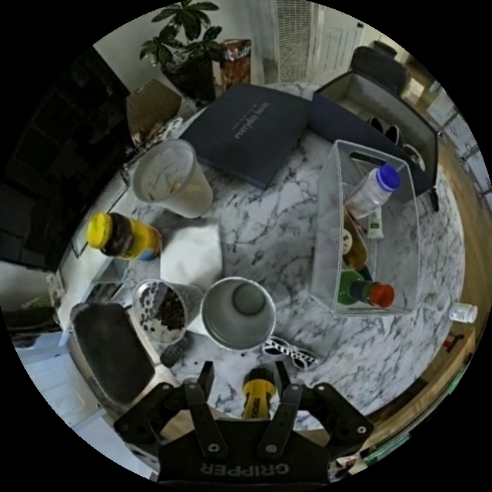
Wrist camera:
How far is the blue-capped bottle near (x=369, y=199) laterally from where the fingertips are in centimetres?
right by 19.4
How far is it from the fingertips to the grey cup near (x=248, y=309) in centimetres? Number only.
17.5
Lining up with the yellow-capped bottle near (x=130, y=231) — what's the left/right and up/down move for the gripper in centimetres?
left by 19.8, then up by 15.1
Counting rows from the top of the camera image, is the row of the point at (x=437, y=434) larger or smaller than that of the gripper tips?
larger
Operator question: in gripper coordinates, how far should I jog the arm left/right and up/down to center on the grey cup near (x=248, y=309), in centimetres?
right by 0.7, then up by 1.1
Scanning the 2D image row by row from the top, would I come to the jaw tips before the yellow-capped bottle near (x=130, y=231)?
no
